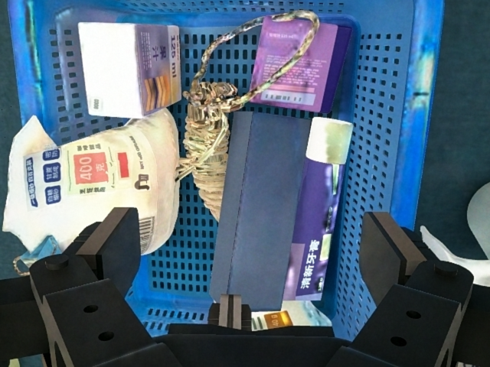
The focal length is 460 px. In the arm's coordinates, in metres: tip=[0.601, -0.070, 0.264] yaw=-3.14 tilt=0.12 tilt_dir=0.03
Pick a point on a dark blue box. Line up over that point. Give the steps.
Dark blue box: at (262, 197)
Spot straight below the gripper: (284, 123)
Error right in the picture ≈ -0.013 m
Error up in the picture ≈ -0.055 m
Picture right, in the arm's axes = (cos(yaw), sin(yaw)) = (cos(-3.14), sin(-3.14)) = (-1.000, -0.002)
Picture up, in the arm's axes = (-sin(yaw), cos(yaw)) = (0.002, -1.000)
Move = error right * picture right + error up * picture up = -0.013 * (-1.000, -0.002) + (-0.055) * (0.002, -1.000) = (0.013, 0.055) m
Goal = tip + move = (0.601, -0.070) + (0.013, 0.055) = (0.614, -0.015) m
Distance to move = sqrt(0.013^2 + 0.055^2) = 0.057 m
Lined up already (within 0.02 m)? 0.057 >= 0.02, so no
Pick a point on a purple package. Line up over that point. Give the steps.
Purple package: at (314, 76)
Spot straight below the gripper: (284, 123)
Error right in the picture ≈ 0.021 m
Error up in the picture ≈ 0.036 m
Picture right, in the arm's axes = (cos(yaw), sin(yaw)) = (cos(-3.14), sin(-3.14)) = (-1.000, -0.002)
Picture up, in the arm's axes = (-sin(yaw), cos(yaw)) = (0.002, -1.000)
Move = error right * picture right + error up * picture up = 0.021 * (-1.000, -0.002) + 0.036 * (0.002, -1.000) = (-0.021, -0.036) m
Goal = tip + move = (0.601, -0.070) + (-0.021, -0.036) = (0.580, -0.106) m
Distance to move = sqrt((-0.021)^2 + (-0.036)^2) = 0.042 m
Lined up already (within 0.02 m)? 0.042 >= 0.02, so no
